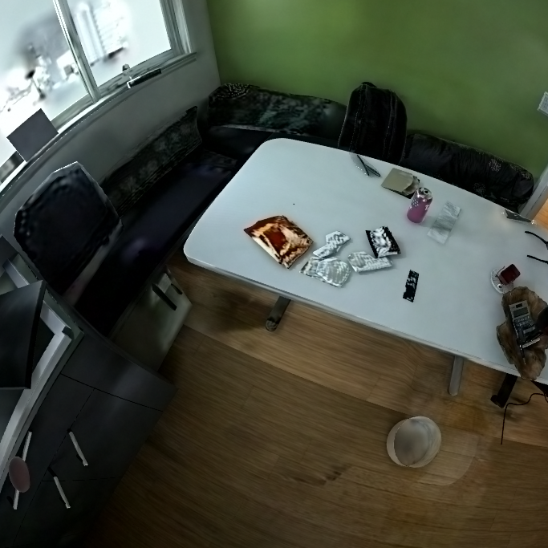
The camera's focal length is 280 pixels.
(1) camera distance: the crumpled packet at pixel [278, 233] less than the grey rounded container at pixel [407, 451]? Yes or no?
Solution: Yes
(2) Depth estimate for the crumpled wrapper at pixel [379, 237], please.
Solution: Approx. 827 millimetres
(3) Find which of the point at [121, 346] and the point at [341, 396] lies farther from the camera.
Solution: The point at [341, 396]
